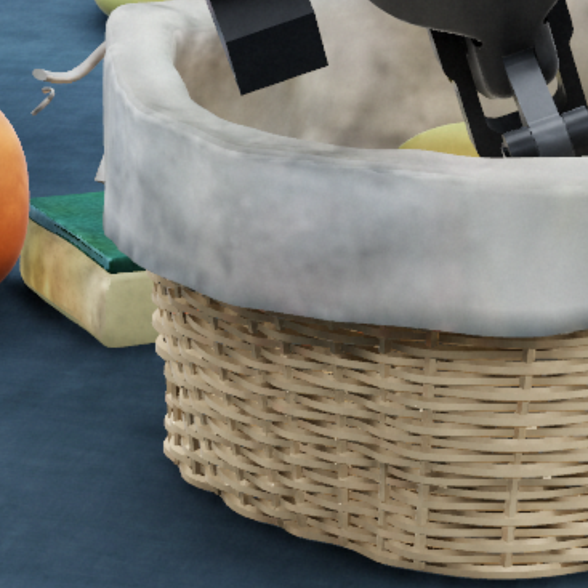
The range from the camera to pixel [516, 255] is 1.3 meters.
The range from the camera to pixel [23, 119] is 1.8 meters.
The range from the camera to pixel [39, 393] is 1.5 meters.
